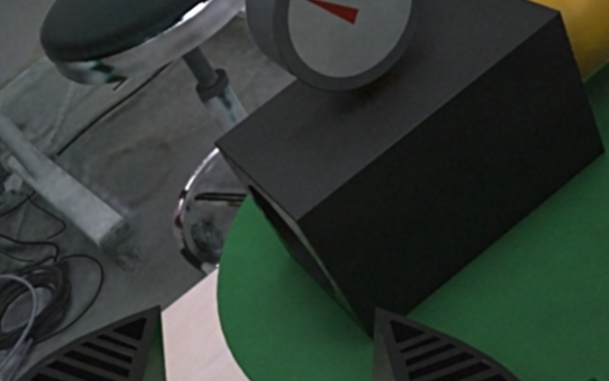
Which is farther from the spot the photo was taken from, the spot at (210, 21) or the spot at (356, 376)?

The spot at (210, 21).

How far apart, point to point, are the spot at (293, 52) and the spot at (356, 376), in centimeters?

About 6.6 centimeters.

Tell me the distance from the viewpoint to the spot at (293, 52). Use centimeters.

About 15.8 centimeters.

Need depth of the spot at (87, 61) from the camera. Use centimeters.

About 103.0 centimeters.

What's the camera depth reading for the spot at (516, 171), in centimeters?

About 17.9 centimeters.

